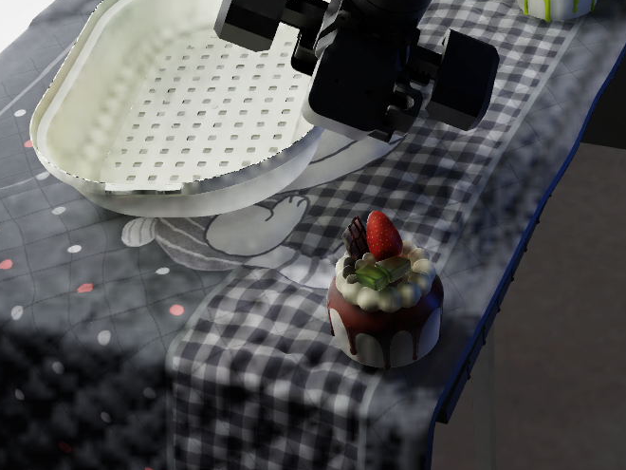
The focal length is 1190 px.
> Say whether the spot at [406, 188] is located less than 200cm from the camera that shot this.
yes
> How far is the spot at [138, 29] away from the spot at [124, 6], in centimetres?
2.2cm
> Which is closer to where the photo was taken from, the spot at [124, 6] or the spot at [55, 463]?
the spot at [55, 463]
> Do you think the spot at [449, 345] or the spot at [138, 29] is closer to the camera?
the spot at [449, 345]
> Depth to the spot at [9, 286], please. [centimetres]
79.1cm
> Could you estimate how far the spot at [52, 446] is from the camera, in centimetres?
80.9cm
